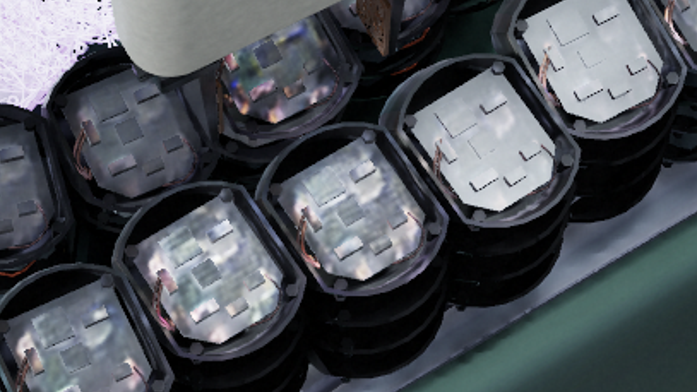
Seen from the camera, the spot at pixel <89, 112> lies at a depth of one hundred twenty-four centimetres.
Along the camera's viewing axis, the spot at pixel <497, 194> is one hundred twenty centimetres out.
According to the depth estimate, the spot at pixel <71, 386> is one hundred sixteen centimetres from the camera.
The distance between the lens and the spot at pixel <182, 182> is one hundred twenty-five centimetres.
